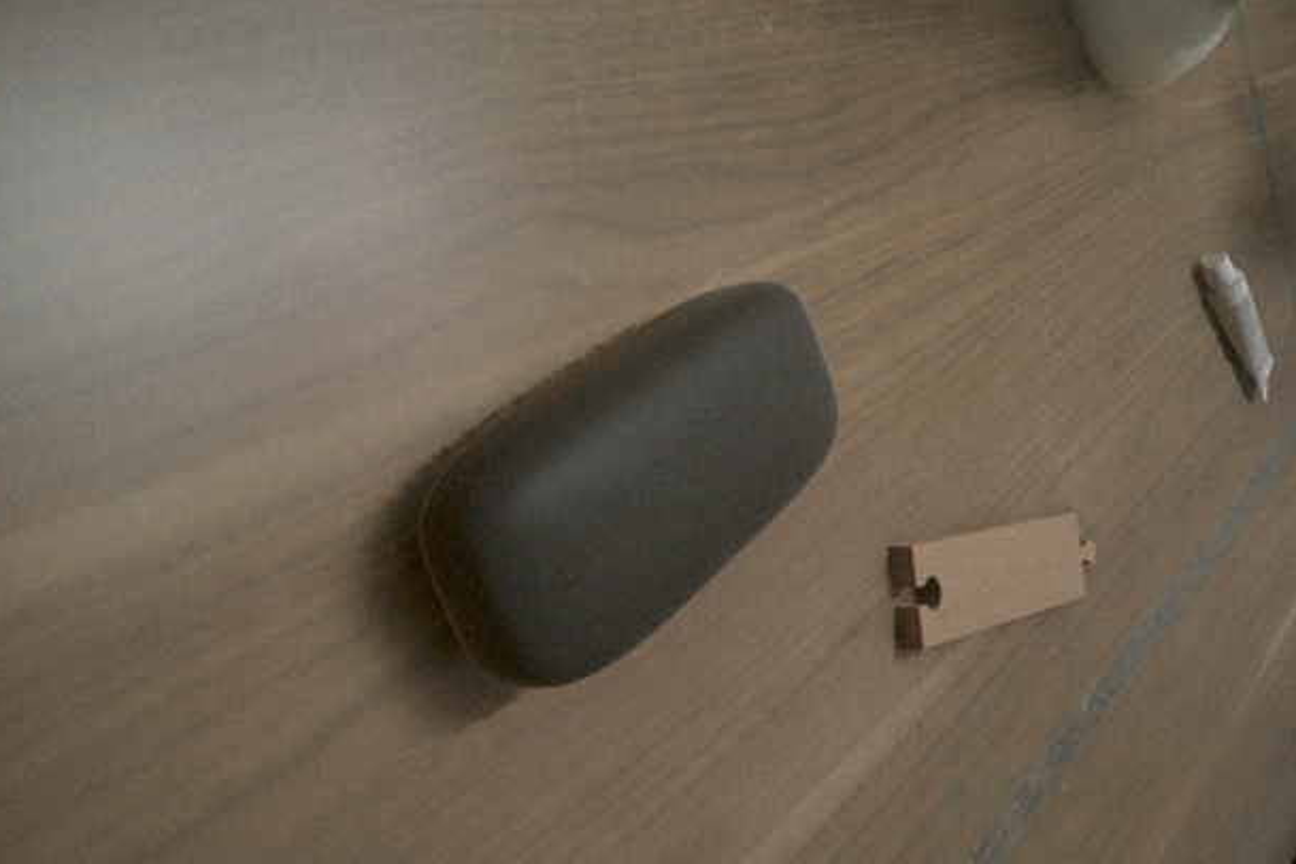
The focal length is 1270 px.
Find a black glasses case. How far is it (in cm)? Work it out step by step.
Location: (648, 490)
Opposite edges: (565, 374), (706, 585)
Size in the image = sqrt((706 - 565)^2 + (585 - 374)^2) = 254 px
Real size ≈ 6.7 cm
Distance from the camera = focal length * real size / size in the image = 1270 * 6.7 / 254 = 33.5 cm
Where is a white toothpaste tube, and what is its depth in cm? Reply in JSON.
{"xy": [1248, 328], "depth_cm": 79.3}
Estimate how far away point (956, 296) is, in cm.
54.7
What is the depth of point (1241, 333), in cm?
79.4
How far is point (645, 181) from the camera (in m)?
0.40
